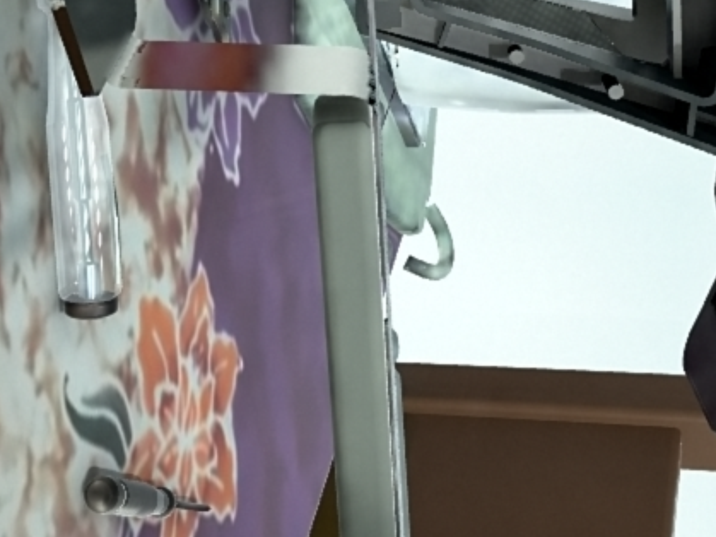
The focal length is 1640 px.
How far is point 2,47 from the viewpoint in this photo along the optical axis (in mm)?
386

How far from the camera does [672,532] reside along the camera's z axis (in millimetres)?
783

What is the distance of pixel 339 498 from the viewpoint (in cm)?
6.7

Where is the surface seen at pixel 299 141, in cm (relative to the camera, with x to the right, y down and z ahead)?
(-2.2, -4.9, 63.3)

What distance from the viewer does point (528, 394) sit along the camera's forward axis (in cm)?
86.2

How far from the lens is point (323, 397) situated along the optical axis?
0.676 m

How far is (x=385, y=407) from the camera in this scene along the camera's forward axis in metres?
0.066

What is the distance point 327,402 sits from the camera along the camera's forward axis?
681 mm

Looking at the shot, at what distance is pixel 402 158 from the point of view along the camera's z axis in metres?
0.746
